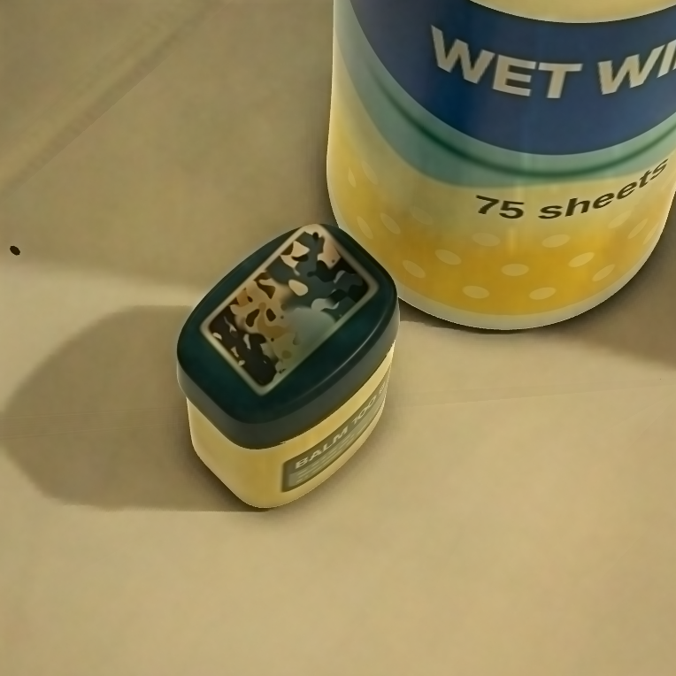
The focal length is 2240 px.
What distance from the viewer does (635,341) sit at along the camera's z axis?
684 mm

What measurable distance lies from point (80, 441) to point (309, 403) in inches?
4.09

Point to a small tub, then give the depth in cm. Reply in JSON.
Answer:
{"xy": [299, 459], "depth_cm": 62.4}

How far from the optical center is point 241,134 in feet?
2.324

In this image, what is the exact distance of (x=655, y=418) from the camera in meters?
0.675

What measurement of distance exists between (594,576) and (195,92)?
0.199m

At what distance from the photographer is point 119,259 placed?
0.691 m

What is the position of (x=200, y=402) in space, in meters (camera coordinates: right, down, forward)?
(-0.037, 0.017, 0.601)

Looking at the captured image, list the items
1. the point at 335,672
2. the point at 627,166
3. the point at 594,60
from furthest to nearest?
1. the point at 335,672
2. the point at 627,166
3. the point at 594,60

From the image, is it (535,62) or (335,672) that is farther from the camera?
(335,672)

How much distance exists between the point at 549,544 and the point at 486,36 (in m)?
0.190

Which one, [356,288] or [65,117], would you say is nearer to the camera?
[356,288]

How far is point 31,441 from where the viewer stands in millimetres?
668

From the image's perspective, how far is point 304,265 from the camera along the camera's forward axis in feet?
1.984

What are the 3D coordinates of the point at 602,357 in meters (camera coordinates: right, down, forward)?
(0.080, 0.006, 0.682)

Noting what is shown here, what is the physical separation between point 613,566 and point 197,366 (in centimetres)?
14.7

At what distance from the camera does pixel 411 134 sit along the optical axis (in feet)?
1.929

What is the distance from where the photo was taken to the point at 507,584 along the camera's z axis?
2.146 ft
